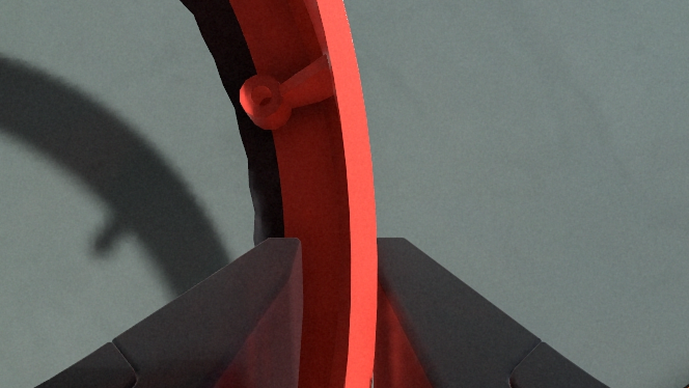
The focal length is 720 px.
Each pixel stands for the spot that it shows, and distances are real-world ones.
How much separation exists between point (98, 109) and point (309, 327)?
139 millimetres

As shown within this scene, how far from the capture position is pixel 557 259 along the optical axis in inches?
8.38

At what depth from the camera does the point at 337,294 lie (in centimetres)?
11.1

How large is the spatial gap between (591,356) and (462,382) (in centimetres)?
17.3

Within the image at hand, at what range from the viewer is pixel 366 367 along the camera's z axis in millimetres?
71

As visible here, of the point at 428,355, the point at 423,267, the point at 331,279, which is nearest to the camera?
the point at 428,355

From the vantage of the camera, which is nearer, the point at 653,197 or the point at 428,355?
the point at 428,355

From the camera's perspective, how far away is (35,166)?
219 mm

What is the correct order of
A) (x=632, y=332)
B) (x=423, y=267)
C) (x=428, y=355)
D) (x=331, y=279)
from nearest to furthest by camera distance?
(x=428, y=355) → (x=423, y=267) → (x=331, y=279) → (x=632, y=332)

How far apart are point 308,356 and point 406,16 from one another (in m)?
0.141

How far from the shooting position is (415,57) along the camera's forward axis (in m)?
0.222

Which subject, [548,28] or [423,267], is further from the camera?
[548,28]

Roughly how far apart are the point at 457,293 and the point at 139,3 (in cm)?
18.7

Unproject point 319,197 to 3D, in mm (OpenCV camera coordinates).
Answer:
(-4, 1, 112)

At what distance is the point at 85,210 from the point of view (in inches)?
8.55

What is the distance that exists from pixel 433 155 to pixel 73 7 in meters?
0.121

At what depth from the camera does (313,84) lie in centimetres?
10.2

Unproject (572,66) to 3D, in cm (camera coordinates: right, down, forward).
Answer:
(7.0, -3.9, 22.1)

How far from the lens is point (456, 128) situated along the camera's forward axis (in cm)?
21.9

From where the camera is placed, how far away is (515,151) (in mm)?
218

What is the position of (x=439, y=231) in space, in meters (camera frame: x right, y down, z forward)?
(0.028, 0.011, 0.215)

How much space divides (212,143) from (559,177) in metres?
0.105
